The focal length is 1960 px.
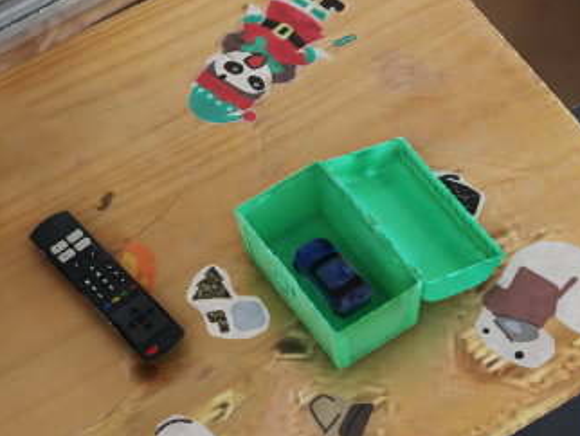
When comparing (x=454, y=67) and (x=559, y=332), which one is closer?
(x=559, y=332)

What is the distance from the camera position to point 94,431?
1.428 m

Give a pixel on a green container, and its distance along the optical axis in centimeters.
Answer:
(395, 195), 151.1 centimeters

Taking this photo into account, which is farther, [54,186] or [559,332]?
[54,186]

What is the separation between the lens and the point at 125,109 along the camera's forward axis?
62.62 inches

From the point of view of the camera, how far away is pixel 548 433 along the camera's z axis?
194.5 cm

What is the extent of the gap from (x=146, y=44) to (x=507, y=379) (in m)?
0.430

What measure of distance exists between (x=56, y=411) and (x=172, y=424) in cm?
8.6

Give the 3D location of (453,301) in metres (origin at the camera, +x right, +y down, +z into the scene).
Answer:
(0.123, 0.063, 1.471)

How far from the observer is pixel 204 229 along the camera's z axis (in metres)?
1.521

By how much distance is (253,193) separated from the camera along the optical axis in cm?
153.7

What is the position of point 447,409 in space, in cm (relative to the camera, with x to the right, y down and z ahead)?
(11.5, 14.0, 142.0)

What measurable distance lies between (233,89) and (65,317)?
24.5 centimetres

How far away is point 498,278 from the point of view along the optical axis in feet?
4.855

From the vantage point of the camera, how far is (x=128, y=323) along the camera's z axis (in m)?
1.457

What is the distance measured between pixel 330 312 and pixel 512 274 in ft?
0.465

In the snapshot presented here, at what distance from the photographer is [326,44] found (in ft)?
5.301

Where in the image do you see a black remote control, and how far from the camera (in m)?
(60, 238), 1.507 m
